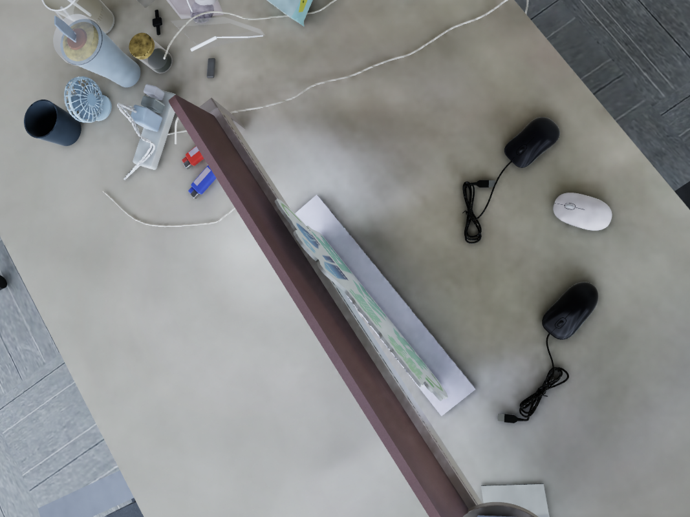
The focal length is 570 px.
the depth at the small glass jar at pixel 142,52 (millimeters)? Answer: 1193 millimetres
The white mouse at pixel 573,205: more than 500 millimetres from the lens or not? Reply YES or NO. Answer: YES
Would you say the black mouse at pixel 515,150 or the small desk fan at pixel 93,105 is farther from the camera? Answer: the small desk fan
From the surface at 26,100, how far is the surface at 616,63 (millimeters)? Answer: 1661 millimetres
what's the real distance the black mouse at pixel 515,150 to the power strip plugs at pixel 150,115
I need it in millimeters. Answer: 739 millimetres
